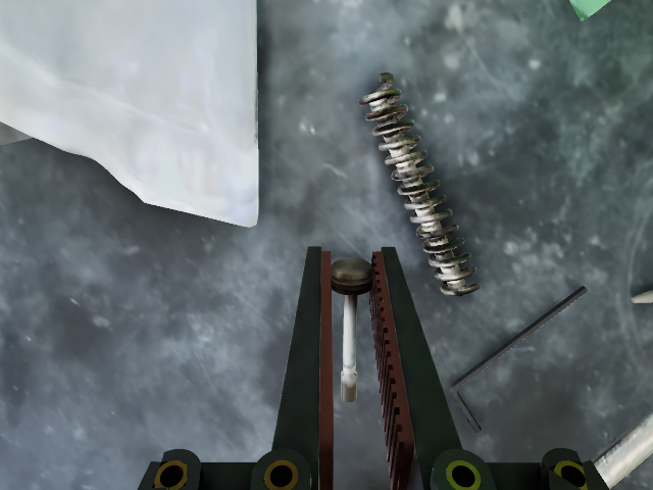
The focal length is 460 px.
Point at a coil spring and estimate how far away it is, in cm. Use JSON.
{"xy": [378, 96], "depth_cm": 17.8}
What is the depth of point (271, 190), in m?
0.200
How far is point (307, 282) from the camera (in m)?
0.136
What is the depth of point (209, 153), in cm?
18.5
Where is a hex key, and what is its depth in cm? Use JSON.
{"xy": [457, 384], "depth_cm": 20.8}
